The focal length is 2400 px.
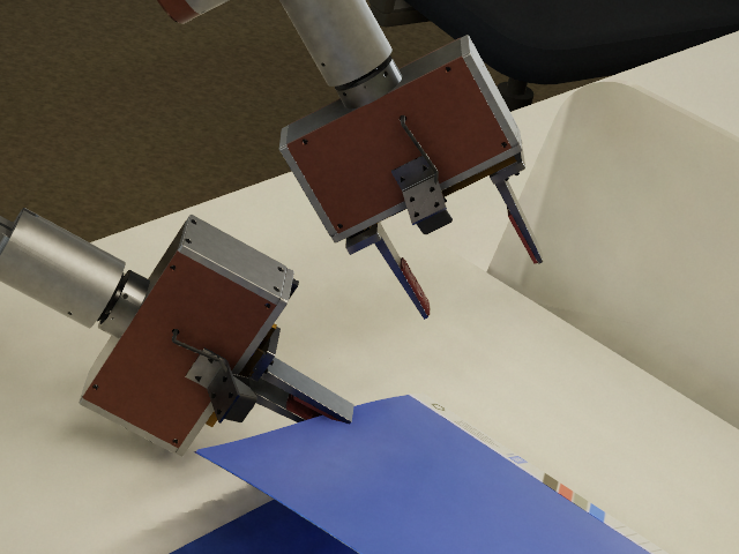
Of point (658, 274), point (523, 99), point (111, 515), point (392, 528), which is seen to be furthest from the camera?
point (523, 99)

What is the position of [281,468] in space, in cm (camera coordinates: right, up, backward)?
(-5.8, -12.6, -157.9)

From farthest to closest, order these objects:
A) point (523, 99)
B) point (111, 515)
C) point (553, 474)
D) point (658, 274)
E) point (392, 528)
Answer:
1. point (523, 99)
2. point (658, 274)
3. point (553, 474)
4. point (111, 515)
5. point (392, 528)

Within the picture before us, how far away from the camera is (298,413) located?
1675 millimetres

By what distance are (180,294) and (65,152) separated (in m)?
1.990

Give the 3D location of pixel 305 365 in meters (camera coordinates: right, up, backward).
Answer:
(-0.049, -0.068, -1.847)

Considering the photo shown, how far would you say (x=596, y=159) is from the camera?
1917 millimetres

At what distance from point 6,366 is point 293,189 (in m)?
0.395

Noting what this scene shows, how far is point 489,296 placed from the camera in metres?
1.989

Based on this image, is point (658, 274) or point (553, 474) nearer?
point (553, 474)

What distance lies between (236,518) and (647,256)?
1.441 ft

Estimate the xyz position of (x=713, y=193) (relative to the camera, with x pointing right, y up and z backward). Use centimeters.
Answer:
(26.5, 6.5, -185.2)

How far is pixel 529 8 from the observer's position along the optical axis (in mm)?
3134

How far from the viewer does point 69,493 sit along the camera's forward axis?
1.655 metres

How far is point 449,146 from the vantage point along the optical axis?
1696mm

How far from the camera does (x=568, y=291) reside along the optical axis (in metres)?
1.969

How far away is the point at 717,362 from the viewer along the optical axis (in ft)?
6.198

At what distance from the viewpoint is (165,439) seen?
168.1cm

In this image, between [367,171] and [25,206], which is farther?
[25,206]

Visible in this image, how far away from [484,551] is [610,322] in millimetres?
434

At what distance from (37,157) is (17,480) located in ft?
6.340

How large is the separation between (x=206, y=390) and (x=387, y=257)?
0.177 m

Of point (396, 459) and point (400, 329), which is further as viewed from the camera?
point (400, 329)
